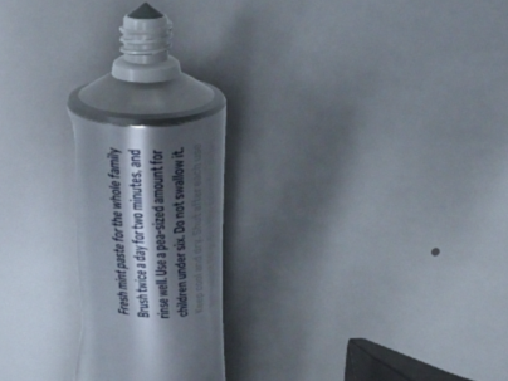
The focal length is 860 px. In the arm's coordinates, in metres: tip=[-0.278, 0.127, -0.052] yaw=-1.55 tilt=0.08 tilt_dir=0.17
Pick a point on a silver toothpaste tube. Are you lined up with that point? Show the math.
Silver toothpaste tube: pixel (132, 132)
Where the gripper would land: (153, 282)
Error right in the picture ~ -0.003 m
Error up in the picture ~ 0.033 m
Picture right, in the arm's axes = (cos(yaw), sin(yaw)) = (cos(-1.55), sin(-1.55)) = (0.021, -1.000)
Picture up, in the arm's axes = (-sin(yaw), cos(yaw)) = (1.000, 0.021)
Move = error right * picture right + error up * picture up = -0.003 * (0.021, -1.000) + 0.033 * (1.000, 0.021) = (0.033, 0.004) m
Target = tip + move = (-0.278, 0.127) + (0.033, 0.004) = (-0.245, 0.131) m
Distance to move = sqrt(0.033**2 + 0.004**2) = 0.033 m
Lined up (within 0.02 m)? 0.033 >= 0.02, so no
